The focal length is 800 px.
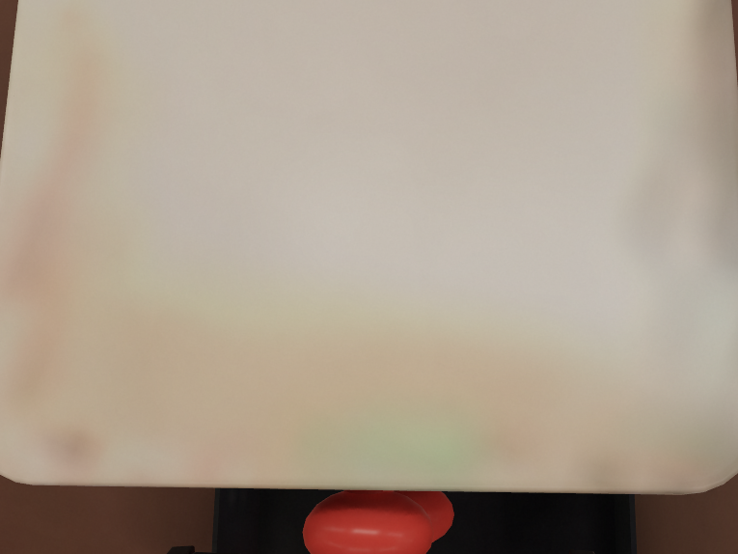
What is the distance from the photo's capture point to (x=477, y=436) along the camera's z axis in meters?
0.130

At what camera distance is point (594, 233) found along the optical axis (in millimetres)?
134

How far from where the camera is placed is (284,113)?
5.87 inches

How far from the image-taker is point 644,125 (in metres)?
0.136

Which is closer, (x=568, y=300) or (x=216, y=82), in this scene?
(x=568, y=300)

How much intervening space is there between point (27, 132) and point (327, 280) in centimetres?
6.7

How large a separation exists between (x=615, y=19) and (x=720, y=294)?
0.052 meters

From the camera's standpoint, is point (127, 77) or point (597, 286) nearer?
point (597, 286)

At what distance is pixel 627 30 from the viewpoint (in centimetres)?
14.0

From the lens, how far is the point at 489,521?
264 millimetres

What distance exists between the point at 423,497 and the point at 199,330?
82 millimetres

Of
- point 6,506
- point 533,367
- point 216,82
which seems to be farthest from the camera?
point 6,506

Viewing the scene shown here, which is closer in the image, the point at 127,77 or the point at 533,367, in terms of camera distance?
the point at 533,367

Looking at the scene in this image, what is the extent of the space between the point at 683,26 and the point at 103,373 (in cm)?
11.9

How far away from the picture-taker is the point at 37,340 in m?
0.148

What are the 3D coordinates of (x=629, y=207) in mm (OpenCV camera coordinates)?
(44, -12, 134)

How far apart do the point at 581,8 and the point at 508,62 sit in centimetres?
1.6

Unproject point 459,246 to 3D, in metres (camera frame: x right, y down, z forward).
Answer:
(0.016, -0.005, 0.138)

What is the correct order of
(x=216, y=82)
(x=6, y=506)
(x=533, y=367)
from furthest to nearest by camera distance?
1. (x=6, y=506)
2. (x=216, y=82)
3. (x=533, y=367)

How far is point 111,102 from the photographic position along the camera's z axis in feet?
0.512

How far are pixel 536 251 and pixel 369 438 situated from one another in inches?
1.66

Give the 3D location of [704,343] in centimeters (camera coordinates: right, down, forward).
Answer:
(5.4, 1.1, 12.7)

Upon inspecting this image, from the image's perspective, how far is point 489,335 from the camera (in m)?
0.133
